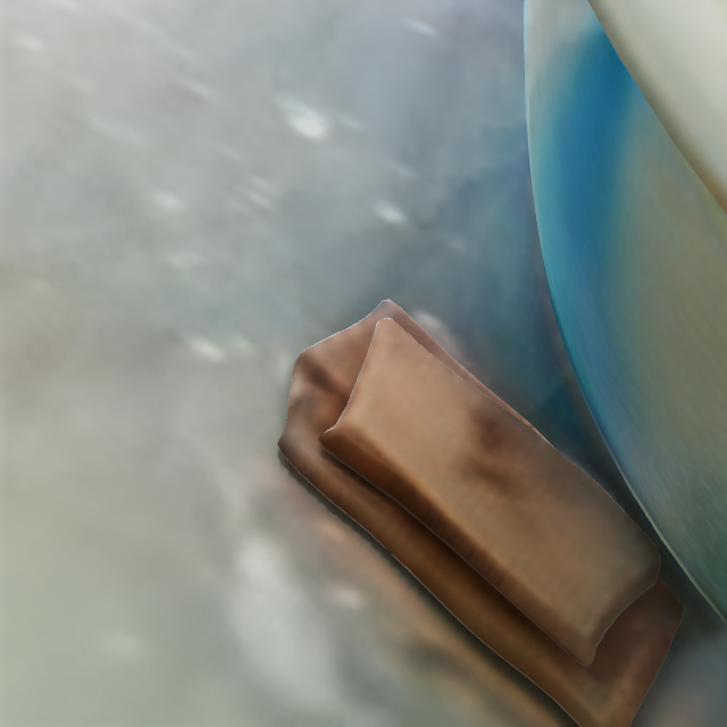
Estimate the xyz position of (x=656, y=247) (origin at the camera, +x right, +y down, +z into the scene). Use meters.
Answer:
(0.050, -0.020, 0.266)

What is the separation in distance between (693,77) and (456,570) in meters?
0.123

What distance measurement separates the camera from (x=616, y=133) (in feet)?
0.889

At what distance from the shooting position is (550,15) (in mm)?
299

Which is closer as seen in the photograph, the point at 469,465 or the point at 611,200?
the point at 611,200

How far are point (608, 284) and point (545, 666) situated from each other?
7.5cm

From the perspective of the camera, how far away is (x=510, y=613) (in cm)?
30.4

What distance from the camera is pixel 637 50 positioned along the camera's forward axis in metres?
0.222

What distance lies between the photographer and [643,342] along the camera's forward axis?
0.282 m

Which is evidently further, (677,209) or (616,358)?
(616,358)

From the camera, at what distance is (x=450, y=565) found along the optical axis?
0.306 metres

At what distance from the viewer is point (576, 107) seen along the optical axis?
0.286m

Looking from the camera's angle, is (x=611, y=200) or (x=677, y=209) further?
(x=611, y=200)

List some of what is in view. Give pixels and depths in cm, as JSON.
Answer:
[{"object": "small brown rag", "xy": [502, 482], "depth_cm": 31.3}]

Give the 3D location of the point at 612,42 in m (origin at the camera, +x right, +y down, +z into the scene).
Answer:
(0.036, -0.047, 0.227)

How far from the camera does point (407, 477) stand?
0.307 meters
